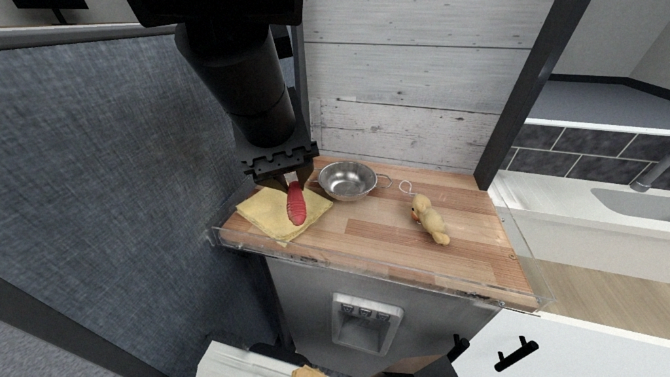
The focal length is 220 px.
The silver metal container at pixel x=351, y=182 sits 408 millimetres from the camera.
In this photo, of pixel x=657, y=216 and the yellow plush duck at pixel x=430, y=215, the more distant one is pixel x=657, y=216.
Of pixel x=493, y=273 and pixel x=236, y=105, the more remote from the camera is pixel x=493, y=273.
